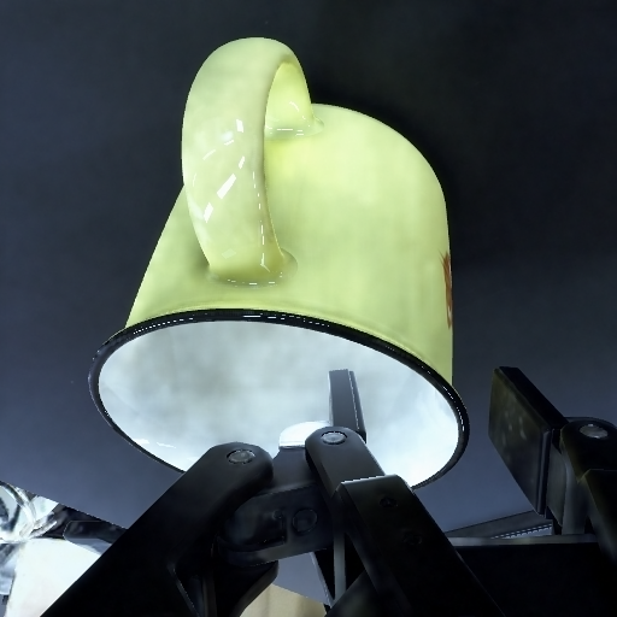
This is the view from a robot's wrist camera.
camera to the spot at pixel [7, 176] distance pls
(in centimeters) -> 22.2
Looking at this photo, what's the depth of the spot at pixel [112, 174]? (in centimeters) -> 21.4
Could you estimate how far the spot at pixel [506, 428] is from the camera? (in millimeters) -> 155
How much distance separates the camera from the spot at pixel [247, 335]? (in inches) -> 8.6
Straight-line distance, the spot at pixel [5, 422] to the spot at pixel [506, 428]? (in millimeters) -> 336
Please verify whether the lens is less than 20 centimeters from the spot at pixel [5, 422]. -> No.
